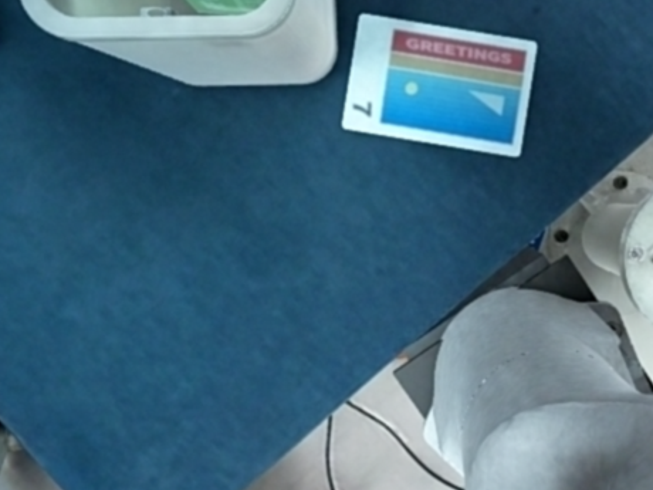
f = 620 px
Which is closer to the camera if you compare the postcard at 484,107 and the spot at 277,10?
The spot at 277,10.
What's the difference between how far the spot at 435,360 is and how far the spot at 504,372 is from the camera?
Approximately 157 mm.
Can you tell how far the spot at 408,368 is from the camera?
Approximately 497 mm.
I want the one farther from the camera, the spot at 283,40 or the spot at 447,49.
The spot at 447,49.
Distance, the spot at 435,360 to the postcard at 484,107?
Approximately 206 mm.
